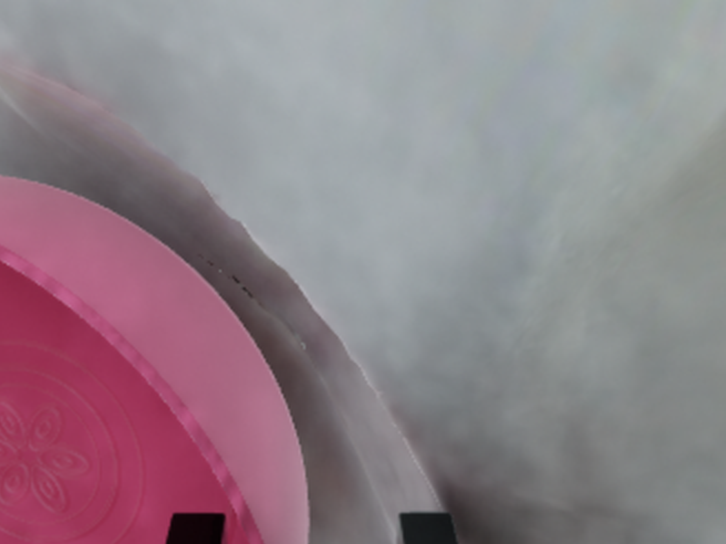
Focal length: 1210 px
Input: Report the depth value at the spot at (204, 423). Answer in a sentence.
Output: The camera is 13.9 cm from the spot at (204, 423).
Input: How far away from the viewer does the spot at (32, 361) sit? Answer in a sentence.
Output: It's roughly 19.5 cm from the lens.
Input: how much deeper in the frame is the spot at (262, 538) than the spot at (704, 169)
Tell me briefly.
Output: By about 2.9 cm.
Input: what is distance between the spot at (388, 503) and the spot at (556, 396)
Tell me briefly.
Output: About 7.6 cm, straight-line.
Input: distance from camera to the spot at (556, 396)? Tell me briefly.
Output: Around 13.0 cm.
Input: In this picture, how far from the camera is the spot at (388, 503)? Tell me briefly.
Output: Close to 20.0 cm.
